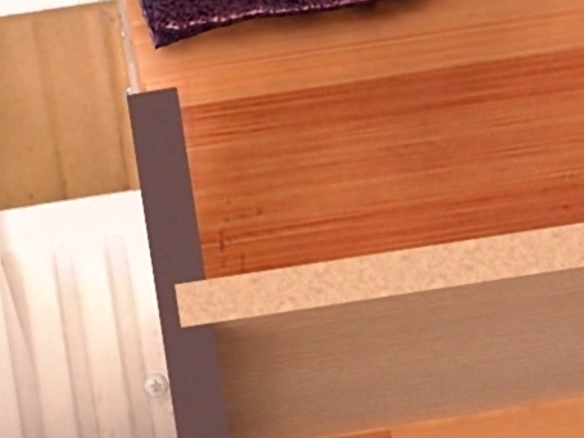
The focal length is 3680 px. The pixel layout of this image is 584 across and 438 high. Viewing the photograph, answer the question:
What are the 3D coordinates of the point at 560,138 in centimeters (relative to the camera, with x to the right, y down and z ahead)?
(9.3, -2.8, 127.7)

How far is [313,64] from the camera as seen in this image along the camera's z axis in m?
1.279

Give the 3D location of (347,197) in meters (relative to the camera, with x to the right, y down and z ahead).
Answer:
(0.019, -0.008, 1.273)

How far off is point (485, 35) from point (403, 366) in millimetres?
262

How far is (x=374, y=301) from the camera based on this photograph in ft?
2.831

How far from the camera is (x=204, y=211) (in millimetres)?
1272

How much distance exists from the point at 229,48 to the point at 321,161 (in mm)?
51

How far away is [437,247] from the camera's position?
857 millimetres

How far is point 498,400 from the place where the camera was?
1.220 meters

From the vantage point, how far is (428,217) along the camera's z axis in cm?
127.2

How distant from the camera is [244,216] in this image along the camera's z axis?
1.272m

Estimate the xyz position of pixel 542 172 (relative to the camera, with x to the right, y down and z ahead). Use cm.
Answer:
(8.7, -1.6, 127.5)

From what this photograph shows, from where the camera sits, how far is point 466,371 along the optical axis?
1093 millimetres

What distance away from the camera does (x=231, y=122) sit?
127.6 cm

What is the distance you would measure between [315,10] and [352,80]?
0.028 metres
